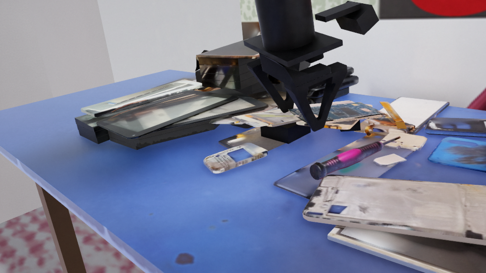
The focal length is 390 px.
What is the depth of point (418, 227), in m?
0.29
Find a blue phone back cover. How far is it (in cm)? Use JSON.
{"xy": [471, 158], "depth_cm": 41.1}
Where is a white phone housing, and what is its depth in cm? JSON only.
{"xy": [225, 156], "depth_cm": 46.1}
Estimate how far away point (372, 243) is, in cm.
29.2
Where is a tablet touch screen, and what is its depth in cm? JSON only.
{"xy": [141, 124], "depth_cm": 51.7}
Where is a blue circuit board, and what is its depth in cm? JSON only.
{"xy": [362, 112], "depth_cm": 50.1}
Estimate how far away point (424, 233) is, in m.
0.28
